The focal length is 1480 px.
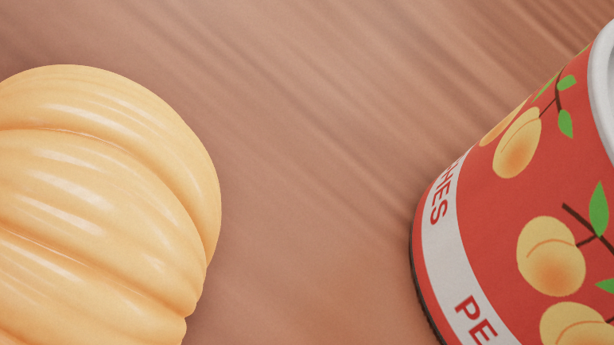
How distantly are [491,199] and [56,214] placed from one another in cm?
9.0

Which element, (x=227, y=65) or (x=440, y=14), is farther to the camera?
(x=440, y=14)

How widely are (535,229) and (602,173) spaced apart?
18mm

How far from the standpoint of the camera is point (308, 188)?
0.927 ft

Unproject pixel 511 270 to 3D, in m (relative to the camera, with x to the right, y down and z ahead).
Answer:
(0.036, 0.017, 0.264)

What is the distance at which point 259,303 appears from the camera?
260mm

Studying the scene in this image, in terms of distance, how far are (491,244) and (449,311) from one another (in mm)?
17

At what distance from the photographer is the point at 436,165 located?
0.307 meters

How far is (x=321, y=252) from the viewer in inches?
10.84

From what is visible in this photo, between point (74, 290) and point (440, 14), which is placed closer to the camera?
point (74, 290)

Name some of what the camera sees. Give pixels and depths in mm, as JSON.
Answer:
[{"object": "orange pumpkin", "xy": [5, 259], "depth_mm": 209}]

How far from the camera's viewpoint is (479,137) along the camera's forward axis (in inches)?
12.59

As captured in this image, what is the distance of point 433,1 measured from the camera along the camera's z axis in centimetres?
33.7

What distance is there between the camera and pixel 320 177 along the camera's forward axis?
0.286m

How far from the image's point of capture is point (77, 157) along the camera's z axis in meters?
0.215

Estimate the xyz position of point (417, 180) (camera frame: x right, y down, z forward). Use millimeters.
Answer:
(22, 2, 301)

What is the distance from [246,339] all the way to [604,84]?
0.246 feet

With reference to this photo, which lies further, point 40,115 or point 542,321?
point 542,321
